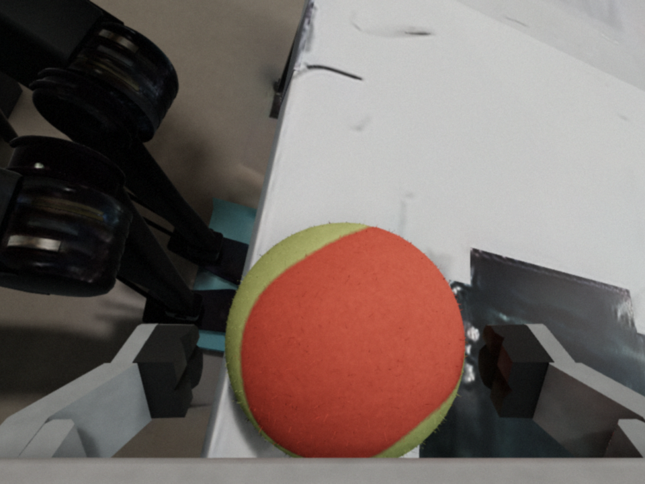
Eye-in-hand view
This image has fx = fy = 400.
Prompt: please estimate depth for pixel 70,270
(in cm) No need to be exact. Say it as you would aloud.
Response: thirty-three centimetres

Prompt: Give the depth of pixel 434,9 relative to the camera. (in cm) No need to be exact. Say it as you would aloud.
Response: twenty-three centimetres

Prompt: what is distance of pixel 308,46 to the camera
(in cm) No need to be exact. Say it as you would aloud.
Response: nineteen centimetres

